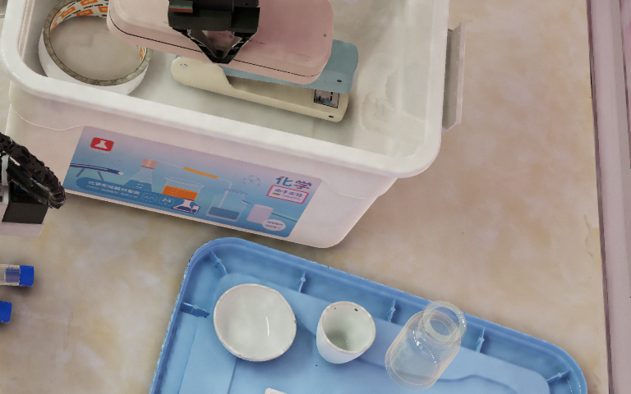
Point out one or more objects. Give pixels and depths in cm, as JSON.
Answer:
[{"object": "white porcelain dish", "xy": [255, 336], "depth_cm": 154.7}, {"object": "white crucible", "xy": [353, 326], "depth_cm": 155.9}, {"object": "clear jar", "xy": [435, 341], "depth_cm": 150.2}]

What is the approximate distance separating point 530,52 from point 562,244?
19.2 centimetres

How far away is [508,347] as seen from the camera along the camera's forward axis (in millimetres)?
1618

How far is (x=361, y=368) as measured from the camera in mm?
1565

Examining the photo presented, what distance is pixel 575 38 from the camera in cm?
180.3

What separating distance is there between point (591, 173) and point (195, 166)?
1.293 ft

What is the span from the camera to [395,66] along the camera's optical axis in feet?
5.232

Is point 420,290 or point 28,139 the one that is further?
point 420,290

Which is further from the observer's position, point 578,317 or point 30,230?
point 578,317

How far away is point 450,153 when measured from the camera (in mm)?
1701

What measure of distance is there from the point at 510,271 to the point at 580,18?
284 mm

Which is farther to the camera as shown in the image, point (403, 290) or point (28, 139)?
point (403, 290)

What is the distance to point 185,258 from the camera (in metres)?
1.577

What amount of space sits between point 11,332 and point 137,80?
244 millimetres

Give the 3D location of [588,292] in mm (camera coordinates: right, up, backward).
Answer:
(225, -79, -1669)

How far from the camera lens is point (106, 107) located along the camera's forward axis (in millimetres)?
1422

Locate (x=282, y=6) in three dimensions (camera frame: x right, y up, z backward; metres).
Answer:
(-0.025, 0.142, -1.510)

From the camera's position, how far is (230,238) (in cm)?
157.6
